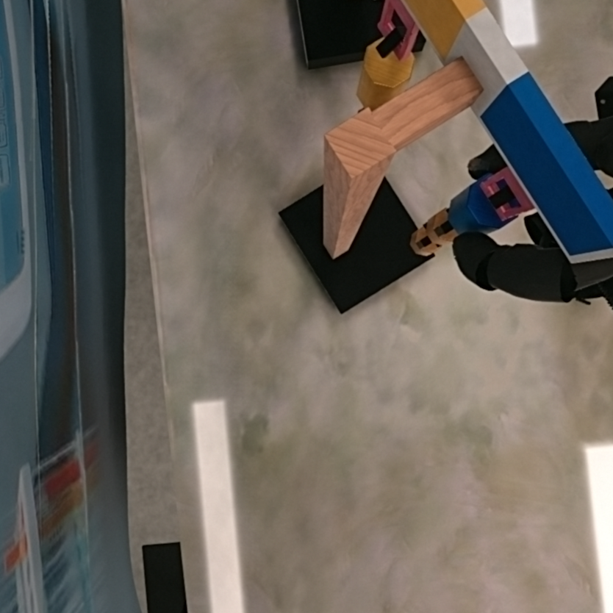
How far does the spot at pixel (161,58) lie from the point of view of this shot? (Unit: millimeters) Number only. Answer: 527
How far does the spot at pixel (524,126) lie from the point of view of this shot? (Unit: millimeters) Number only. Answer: 160
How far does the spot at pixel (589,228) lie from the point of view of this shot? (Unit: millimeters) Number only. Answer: 160
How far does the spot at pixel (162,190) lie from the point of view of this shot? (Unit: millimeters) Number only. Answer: 528
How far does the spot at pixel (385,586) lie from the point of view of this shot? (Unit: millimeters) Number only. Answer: 525
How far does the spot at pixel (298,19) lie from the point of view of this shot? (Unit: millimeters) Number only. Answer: 522
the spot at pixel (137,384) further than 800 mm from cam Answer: Yep
